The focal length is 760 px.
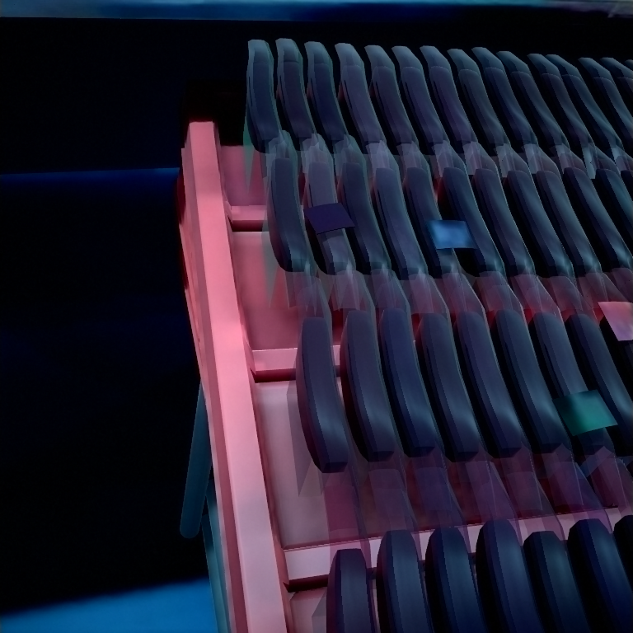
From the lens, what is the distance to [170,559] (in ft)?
3.336

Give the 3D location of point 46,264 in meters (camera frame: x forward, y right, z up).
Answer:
(1.285, -0.456, 0.087)

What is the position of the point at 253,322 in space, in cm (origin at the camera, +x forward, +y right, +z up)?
(46.3, -3.8, -0.4)

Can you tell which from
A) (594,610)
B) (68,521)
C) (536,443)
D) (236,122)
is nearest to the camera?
(594,610)

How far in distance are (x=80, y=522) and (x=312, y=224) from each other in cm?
75.7

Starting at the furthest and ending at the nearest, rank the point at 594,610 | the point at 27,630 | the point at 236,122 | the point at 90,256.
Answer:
1. the point at 90,256
2. the point at 27,630
3. the point at 236,122
4. the point at 594,610

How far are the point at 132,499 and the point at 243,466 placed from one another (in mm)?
736

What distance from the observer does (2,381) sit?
1.138 metres

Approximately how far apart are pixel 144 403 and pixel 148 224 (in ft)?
1.234

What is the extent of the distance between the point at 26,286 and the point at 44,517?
1.337 ft

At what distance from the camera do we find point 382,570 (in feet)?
1.059

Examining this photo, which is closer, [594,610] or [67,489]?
[594,610]

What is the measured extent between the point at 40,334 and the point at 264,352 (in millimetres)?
861

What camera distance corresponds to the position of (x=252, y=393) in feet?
1.341

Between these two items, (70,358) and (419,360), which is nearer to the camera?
(419,360)

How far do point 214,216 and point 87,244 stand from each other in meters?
0.908

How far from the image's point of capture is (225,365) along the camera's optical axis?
0.416m

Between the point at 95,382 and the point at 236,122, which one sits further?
the point at 95,382

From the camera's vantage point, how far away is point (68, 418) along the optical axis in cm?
111.8

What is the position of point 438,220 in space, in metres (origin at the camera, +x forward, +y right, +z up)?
(0.442, 0.071, 0.056)

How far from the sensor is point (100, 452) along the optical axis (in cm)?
109.4

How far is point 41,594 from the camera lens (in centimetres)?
96.3

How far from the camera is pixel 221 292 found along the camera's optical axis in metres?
0.447
